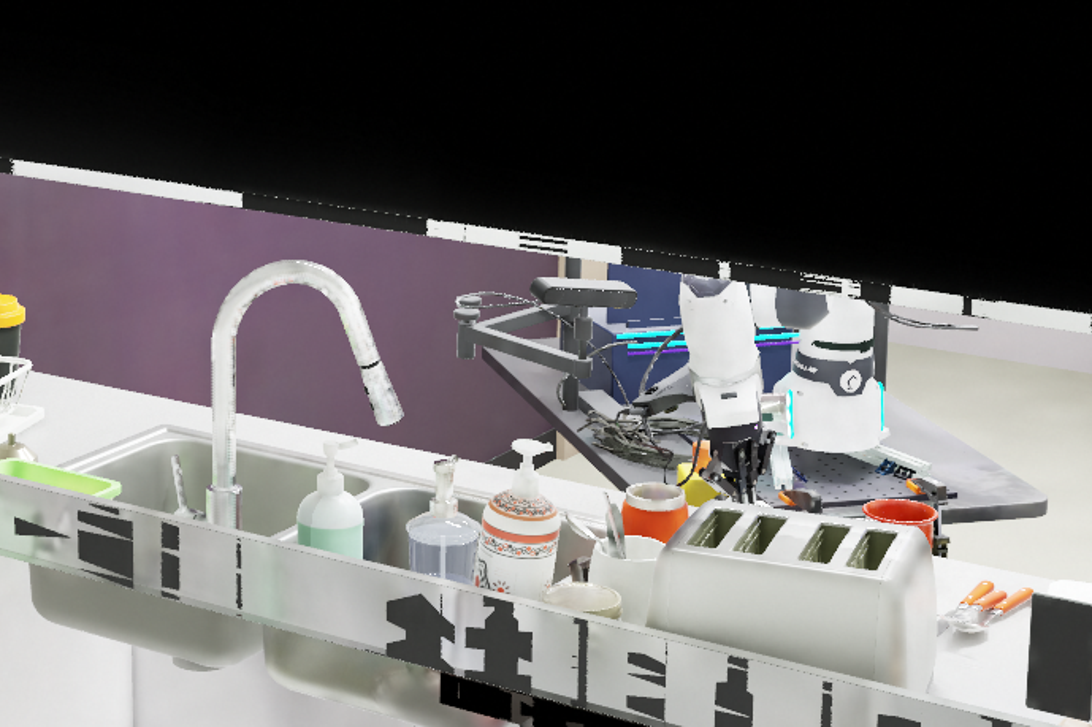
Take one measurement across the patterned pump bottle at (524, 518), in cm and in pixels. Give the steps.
True size ≈ 8.7 cm
Edges: (483, 512), (560, 524)
Size in the image = √((560 − 483)² + (524 − 512)²) = 78 px
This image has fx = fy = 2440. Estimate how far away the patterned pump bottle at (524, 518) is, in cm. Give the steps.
Depth = focal length × true size / size in the image = 2440 × 8.7 / 78 = 272.2 cm
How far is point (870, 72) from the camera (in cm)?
233.5
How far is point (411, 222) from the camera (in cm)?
266.2
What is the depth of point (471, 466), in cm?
345.3
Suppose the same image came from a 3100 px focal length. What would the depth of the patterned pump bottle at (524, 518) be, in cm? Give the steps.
Depth = focal length × true size / size in the image = 3100 × 8.7 / 78 = 345.8 cm
